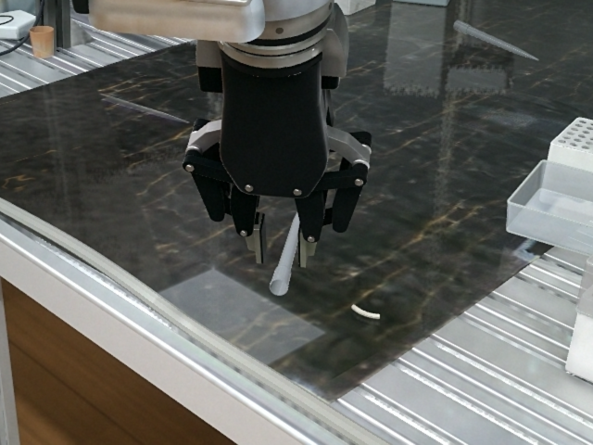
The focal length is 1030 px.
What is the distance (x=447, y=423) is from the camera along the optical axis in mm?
637

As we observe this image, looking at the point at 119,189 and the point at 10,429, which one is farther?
the point at 10,429

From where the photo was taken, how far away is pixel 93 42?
4.231 ft

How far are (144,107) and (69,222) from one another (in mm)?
271

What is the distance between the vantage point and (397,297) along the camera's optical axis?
76.6cm

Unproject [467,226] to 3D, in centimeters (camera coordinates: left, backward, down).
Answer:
(-14.5, -87.2, 0.4)

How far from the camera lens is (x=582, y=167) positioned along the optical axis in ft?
2.89

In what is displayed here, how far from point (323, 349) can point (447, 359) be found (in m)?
0.09

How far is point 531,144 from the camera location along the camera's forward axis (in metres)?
1.04

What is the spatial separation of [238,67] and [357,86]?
0.59 meters

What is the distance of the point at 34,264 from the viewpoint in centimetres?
80.4

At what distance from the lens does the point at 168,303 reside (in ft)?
2.40

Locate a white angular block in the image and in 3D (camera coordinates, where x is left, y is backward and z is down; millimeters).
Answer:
(10,23), at (359, -1289, -249)

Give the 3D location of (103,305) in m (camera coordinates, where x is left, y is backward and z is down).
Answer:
(0.141, -0.747, 0.060)

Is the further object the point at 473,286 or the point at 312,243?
the point at 473,286

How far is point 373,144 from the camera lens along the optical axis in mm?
1025

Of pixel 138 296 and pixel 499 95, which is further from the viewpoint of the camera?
pixel 499 95

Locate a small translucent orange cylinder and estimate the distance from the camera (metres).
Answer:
(42,39), 1.213 metres

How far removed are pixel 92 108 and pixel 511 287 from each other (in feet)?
1.69
